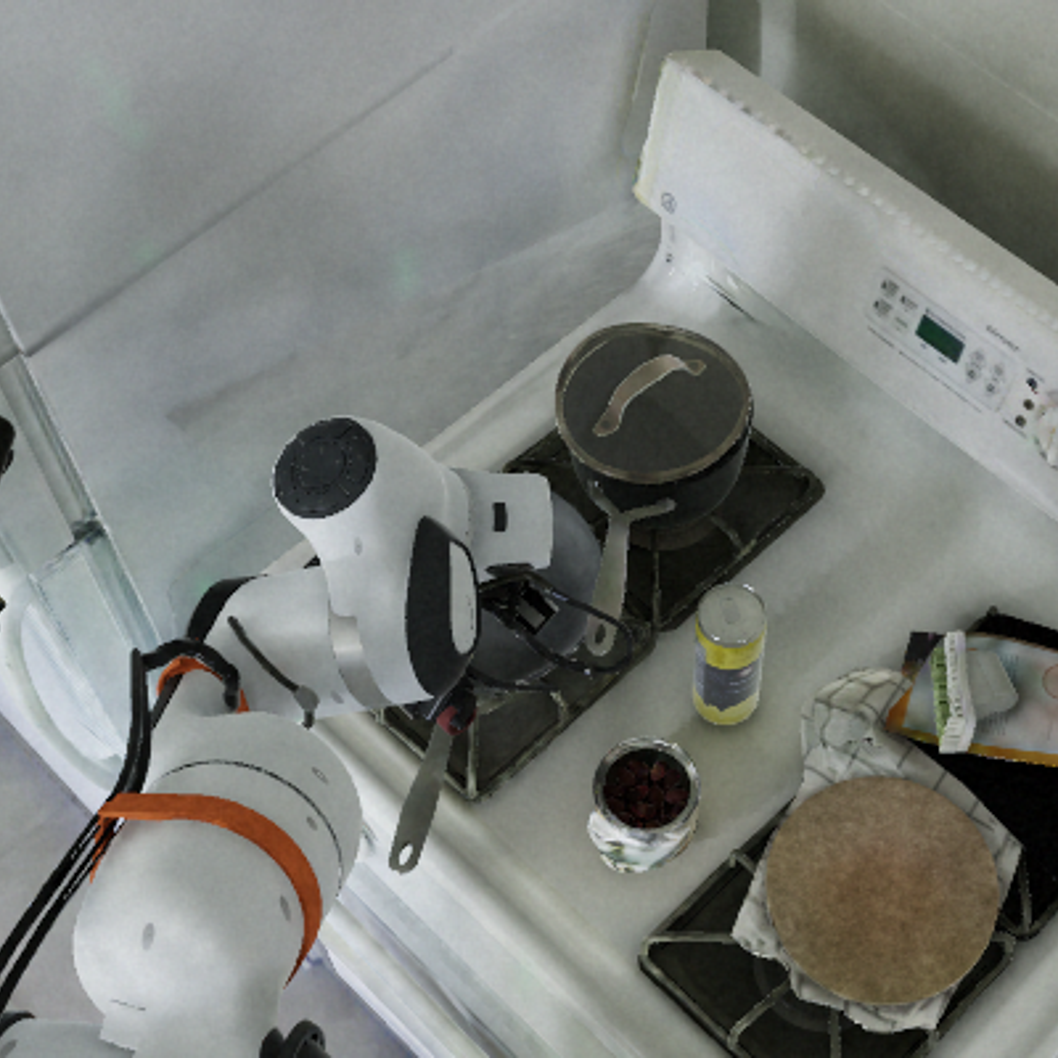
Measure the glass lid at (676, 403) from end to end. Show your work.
Actual size ≈ 16.3 cm
Endpoints: (556, 403), (751, 403)
Apparent size = 751 − 556 = 195 px
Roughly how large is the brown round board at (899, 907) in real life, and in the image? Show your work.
Actual size ≈ 18.1 cm
Endpoints: (798, 806), (965, 973)
Apparent size = √((965 − 798)² + (973 − 806)²) = 236 px
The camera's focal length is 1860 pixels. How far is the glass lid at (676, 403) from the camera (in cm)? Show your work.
Depth = focal length × actual size ÷ apparent size = 1860 × 16.3 ÷ 195 = 155.5 cm
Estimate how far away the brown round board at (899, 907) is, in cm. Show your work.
Depth = focal length × actual size ÷ apparent size = 1860 × 18.1 ÷ 236 = 142.7 cm
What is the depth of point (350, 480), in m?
1.124
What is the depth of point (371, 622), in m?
1.130
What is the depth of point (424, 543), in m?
1.153
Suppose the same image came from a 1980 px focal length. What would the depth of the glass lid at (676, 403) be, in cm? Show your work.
Depth = focal length × actual size ÷ apparent size = 1980 × 16.3 ÷ 195 = 165.5 cm
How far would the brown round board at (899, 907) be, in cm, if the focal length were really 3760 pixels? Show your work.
Depth = focal length × actual size ÷ apparent size = 3760 × 18.1 ÷ 236 = 288.4 cm
